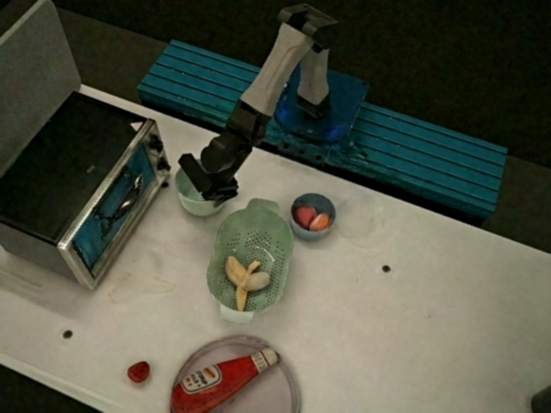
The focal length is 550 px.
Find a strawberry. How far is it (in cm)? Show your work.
Location: (133, 372)
Opposite edges: (129, 377), (149, 367)
Span in the image = sqrt((149 - 129)^2 + (377 - 367)^2) = 22 px
Physical span: about 4.5 cm
Depth = focal length * physical span / span in the image = 550 * 4.5 / 22 = 112.5 cm
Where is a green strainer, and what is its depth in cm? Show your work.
Location: (260, 209)
Opposite edges: (212, 253), (288, 268)
Span in the image = sqrt((288 - 212)^2 + (268 - 253)^2) = 77 px
Physical span: about 17.9 cm
Depth = focal length * physical span / span in the image = 550 * 17.9 / 77 = 127.9 cm
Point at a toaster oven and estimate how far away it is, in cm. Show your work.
Location: (106, 191)
Opposite edges: (28, 260), (127, 110)
Span in the image = sqrt((127 - 28)^2 + (260 - 110)^2) = 180 px
Physical span: about 41.1 cm
Depth = focal length * physical span / span in the image = 550 * 41.1 / 180 = 125.6 cm
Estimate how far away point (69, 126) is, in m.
1.277
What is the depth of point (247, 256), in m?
1.348
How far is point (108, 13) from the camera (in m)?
2.638
